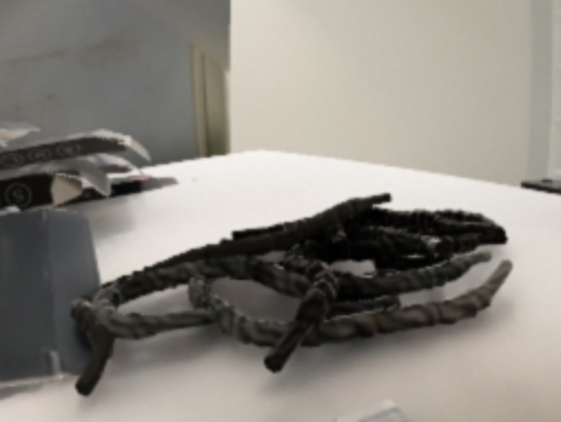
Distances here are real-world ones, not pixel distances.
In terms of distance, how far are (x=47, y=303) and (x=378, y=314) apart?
8.5 centimetres

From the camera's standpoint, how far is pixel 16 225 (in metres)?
0.14

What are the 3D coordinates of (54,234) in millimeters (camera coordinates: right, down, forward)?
(-72, 6, 136)

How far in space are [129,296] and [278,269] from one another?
4.1cm

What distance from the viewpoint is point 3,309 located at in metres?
0.10

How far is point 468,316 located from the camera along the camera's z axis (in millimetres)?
100

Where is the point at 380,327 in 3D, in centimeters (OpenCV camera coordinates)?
(2.1, 2.5, 9.6)

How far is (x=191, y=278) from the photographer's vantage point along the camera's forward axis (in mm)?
123

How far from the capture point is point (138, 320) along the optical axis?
98 mm

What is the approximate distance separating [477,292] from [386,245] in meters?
0.04

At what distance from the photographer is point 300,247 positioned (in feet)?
0.42

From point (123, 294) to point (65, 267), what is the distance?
0.079 ft

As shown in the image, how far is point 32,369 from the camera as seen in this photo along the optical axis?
0.303 ft

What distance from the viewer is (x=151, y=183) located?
36.5 centimetres
